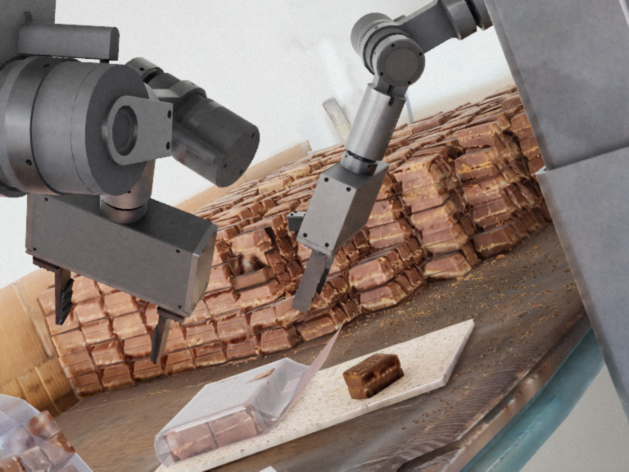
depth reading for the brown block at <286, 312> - 1.80 m
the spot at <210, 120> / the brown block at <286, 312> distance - 0.62 m
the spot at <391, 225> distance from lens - 2.06 m
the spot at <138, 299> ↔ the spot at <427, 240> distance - 0.40 m
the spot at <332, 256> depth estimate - 1.73 m
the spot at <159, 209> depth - 1.35 m
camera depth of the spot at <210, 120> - 1.20 m
